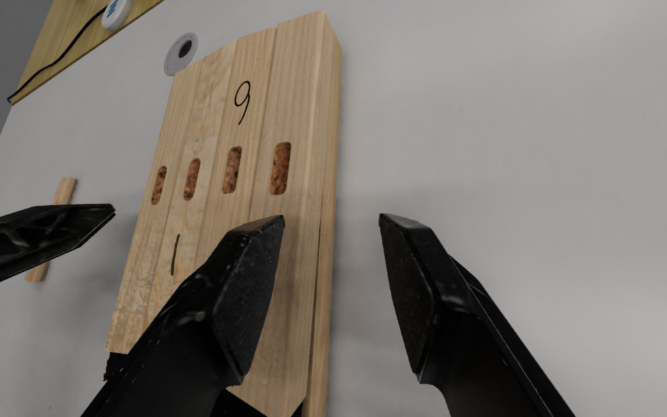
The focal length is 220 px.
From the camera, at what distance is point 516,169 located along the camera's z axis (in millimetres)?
109

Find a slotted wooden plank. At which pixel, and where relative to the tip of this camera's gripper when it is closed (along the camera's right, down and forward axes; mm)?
[192,193], offset (-95, -14, 58)

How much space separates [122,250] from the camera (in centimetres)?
23.0

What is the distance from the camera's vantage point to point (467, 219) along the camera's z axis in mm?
112

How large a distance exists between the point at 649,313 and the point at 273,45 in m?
0.22

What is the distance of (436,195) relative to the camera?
0.12m

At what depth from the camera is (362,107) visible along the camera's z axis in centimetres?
15.2

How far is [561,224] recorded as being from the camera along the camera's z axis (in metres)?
0.10

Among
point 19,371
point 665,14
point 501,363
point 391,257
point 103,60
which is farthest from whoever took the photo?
point 103,60

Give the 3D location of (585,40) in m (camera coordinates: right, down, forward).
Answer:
(0.124, -0.083, 0.109)

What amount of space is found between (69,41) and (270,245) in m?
0.82

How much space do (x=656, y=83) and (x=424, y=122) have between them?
93 mm

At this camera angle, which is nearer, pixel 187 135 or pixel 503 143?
pixel 503 143

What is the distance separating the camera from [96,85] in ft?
1.21

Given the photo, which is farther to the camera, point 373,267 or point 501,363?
point 373,267

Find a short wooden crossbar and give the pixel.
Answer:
(66, 197)

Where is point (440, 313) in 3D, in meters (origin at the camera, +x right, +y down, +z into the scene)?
(0.020, 0.020, 0.042)

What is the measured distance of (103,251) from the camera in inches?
9.61

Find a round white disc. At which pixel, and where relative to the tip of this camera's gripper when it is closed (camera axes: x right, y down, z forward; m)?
[120,14], offset (-0.365, -0.338, 0.287)

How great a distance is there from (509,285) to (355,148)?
0.11m
